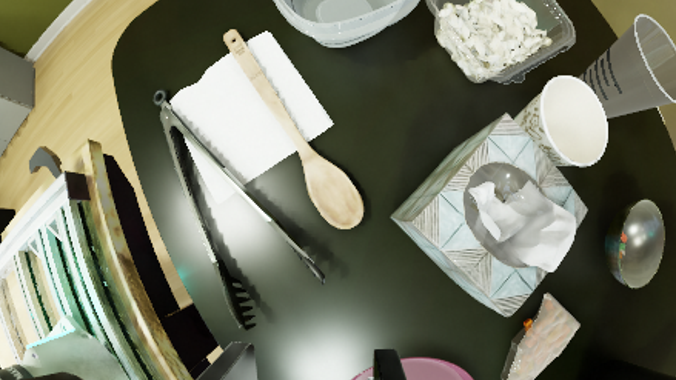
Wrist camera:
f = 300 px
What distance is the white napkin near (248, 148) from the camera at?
approx. 34 centimetres
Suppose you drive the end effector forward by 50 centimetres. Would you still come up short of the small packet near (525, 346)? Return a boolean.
false
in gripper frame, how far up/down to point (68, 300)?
down 8 centimetres
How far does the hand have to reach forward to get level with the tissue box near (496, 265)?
approx. 11 centimetres
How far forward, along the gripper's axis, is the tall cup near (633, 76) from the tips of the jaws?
approx. 9 centimetres
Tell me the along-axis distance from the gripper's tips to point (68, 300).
approx. 17 centimetres
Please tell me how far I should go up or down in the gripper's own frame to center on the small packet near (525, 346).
down 12 centimetres
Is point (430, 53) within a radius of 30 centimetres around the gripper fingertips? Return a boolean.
false
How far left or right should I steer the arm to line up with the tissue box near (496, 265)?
right 11 centimetres
